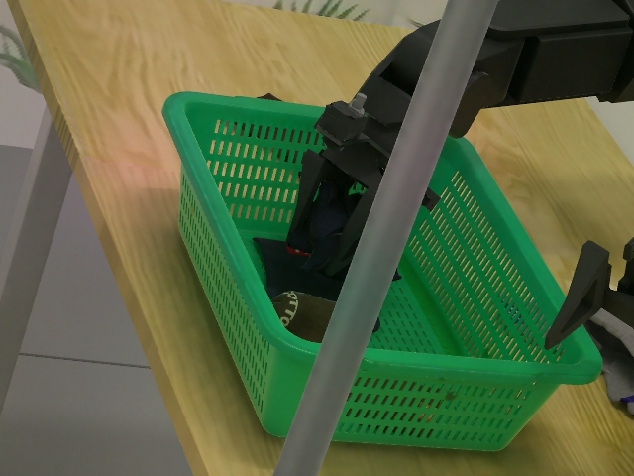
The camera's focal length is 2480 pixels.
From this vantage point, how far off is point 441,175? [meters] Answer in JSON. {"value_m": 2.10}
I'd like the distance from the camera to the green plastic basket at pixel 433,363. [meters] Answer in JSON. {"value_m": 1.79}
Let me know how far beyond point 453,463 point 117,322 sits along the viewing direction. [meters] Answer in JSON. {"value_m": 1.40}
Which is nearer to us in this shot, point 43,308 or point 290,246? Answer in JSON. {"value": "point 290,246"}
